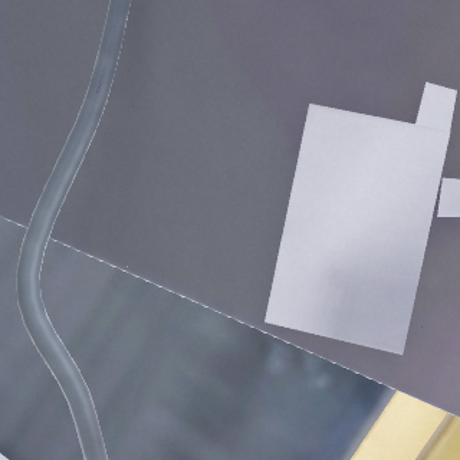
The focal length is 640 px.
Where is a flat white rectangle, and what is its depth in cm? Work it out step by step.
Pixel: (347, 200)
Edge pixels: (333, 337), (379, 118)
Apparent size = √((379 - 333)² + (337 - 118)²) = 224 px
Real size ≈ 5.5 cm
Depth = focal length · real size / apparent size = 640 · 5.5 / 224 = 15.7 cm
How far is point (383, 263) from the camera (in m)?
0.16
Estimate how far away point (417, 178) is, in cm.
15.8
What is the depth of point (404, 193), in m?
0.16
